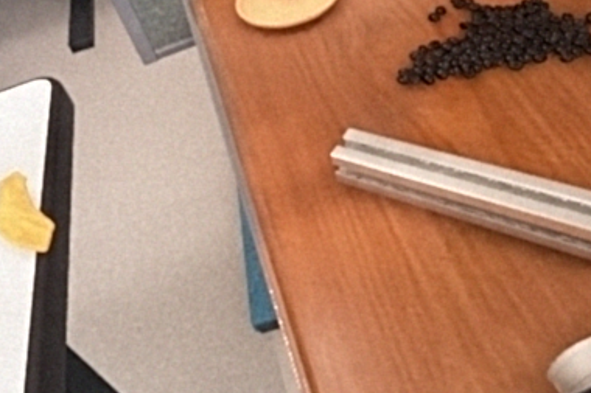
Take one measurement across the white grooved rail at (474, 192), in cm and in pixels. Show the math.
True span ≈ 2.9 cm
Edges: (466, 221), (483, 163)
Apparent span = sqrt((483 - 466)^2 + (221 - 163)^2) = 60 px
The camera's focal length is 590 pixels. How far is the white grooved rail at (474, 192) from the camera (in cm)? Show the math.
Depth = focal length * true span / apparent span = 590 * 2.9 / 60 = 28.5 cm
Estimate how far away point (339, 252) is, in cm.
27.9
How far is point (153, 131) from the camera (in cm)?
149.3
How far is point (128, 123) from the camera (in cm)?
153.3
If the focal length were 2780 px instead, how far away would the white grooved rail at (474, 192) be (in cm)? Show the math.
Depth = focal length * true span / apparent span = 2780 * 2.9 / 60 = 134.4 cm
